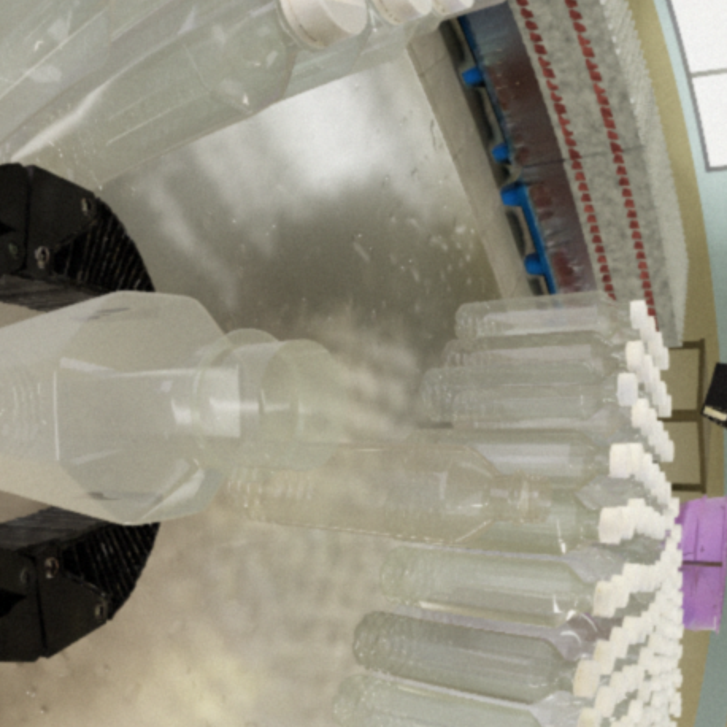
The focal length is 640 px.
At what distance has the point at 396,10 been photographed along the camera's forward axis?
0.23 meters

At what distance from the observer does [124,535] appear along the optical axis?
159 mm

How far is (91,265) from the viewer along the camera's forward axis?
0.15 meters

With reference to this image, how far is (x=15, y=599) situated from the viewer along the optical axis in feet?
0.36

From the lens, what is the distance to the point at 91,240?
14.8cm

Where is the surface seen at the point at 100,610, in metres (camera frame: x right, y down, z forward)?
(-0.066, 0.061, 0.141)

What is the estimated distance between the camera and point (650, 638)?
753 mm

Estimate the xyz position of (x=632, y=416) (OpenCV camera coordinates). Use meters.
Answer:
(0.272, 0.051, 0.602)

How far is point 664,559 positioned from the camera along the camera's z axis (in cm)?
80.3

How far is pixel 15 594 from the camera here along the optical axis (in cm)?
11.2
